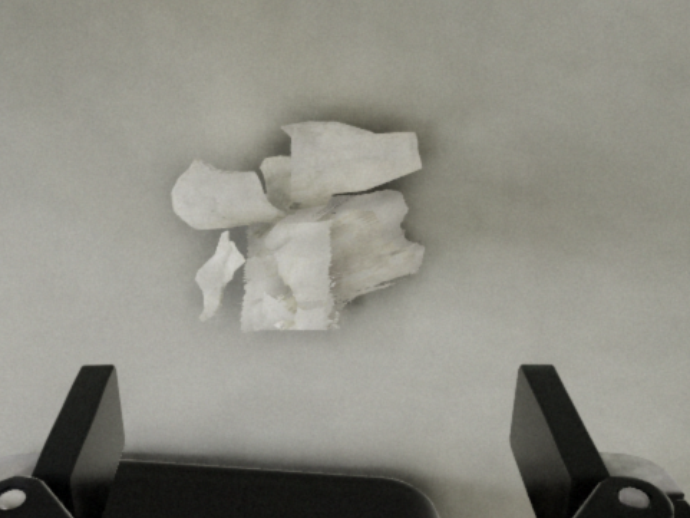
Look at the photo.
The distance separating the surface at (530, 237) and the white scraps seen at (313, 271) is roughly 70 mm.
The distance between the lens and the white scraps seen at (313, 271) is 218 mm.
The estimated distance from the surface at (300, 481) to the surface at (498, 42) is 163 mm.
